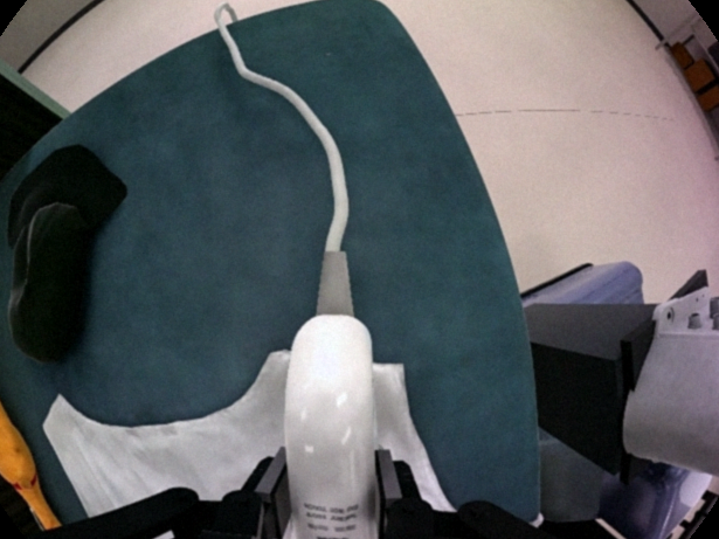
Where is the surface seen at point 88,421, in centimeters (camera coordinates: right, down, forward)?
(-24.2, 13.6, 15.7)

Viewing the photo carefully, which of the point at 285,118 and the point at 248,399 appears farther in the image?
the point at 285,118

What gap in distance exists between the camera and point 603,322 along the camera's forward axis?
0.263 meters

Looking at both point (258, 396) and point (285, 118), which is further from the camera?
point (285, 118)

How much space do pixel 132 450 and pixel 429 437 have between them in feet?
0.768

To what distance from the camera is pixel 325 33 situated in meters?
0.196

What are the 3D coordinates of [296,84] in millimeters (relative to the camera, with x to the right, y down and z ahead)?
(-48, -140, 189)

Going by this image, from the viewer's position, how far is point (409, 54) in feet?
0.638

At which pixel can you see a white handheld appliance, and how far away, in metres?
[337,419], 0.074 metres

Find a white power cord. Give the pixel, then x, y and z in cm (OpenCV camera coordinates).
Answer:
(341, 208), at (-0.8, -2.6, 12.5)

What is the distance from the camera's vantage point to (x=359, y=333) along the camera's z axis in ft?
0.320

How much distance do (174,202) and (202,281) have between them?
0.208ft

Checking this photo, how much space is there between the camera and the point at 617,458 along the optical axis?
16.7cm

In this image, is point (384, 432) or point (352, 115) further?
point (352, 115)

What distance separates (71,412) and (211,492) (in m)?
0.163

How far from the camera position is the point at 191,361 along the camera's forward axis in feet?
0.556

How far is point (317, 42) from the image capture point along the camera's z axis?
0.194 m

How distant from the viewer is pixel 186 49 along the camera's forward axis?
7.64 inches

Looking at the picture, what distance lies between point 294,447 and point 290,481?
0.060ft
